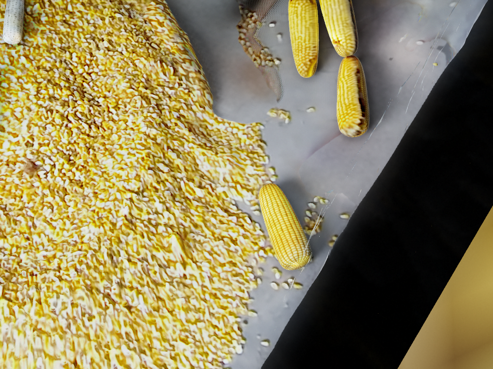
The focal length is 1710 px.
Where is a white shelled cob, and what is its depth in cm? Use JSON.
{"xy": [15, 19], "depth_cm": 292.6}
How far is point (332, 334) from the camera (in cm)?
281.2
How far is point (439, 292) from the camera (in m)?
2.873
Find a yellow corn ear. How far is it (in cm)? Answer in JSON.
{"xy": [346, 106], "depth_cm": 297.8}
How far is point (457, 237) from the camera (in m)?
2.930
